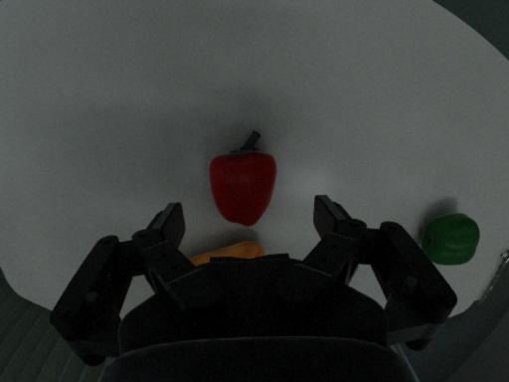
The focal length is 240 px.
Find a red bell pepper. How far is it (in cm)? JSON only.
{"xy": [248, 183], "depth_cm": 18.9}
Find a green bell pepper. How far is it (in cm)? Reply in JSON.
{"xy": [461, 242], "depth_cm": 22.2}
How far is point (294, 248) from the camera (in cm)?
28.5
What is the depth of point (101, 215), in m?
0.26
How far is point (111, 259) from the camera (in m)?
0.09
